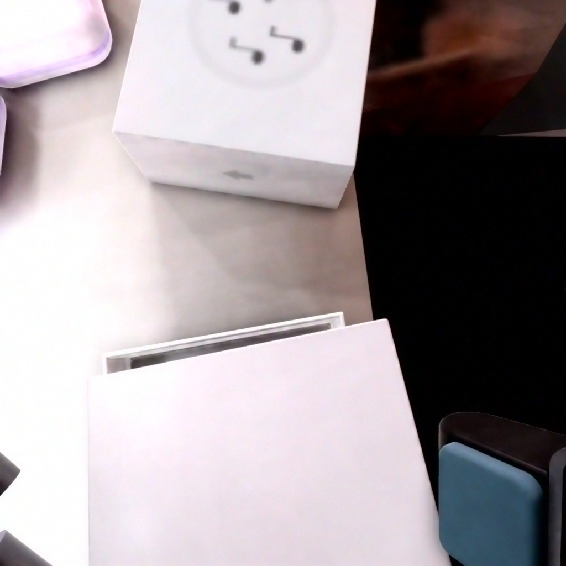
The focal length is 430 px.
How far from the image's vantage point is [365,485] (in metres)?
0.094

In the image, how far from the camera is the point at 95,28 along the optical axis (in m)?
0.190

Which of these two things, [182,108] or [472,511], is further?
[182,108]

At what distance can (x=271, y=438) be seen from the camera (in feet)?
0.327

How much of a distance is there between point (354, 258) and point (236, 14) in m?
0.108

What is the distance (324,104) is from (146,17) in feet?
0.243

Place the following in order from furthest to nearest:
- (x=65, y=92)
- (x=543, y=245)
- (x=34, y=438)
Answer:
(x=543, y=245)
(x=65, y=92)
(x=34, y=438)

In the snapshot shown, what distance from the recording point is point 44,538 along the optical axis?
0.177 metres

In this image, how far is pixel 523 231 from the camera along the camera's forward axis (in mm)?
564

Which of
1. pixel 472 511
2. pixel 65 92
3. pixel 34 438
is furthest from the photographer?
pixel 65 92

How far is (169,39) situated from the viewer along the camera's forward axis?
161 mm

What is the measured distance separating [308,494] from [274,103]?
128 mm

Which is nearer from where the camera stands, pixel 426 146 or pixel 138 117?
pixel 138 117

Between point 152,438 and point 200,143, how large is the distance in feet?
0.329

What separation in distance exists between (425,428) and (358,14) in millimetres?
475

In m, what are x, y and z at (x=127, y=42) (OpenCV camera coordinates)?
(-0.076, -0.117, 0.212)

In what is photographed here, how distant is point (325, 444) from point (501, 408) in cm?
51.4

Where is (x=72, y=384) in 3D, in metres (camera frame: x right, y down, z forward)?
(-0.090, 0.044, 0.186)

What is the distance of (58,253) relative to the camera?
195mm

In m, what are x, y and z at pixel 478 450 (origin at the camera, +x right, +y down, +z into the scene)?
(0.035, 0.030, 0.079)

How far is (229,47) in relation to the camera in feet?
0.526

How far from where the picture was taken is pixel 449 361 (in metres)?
0.536
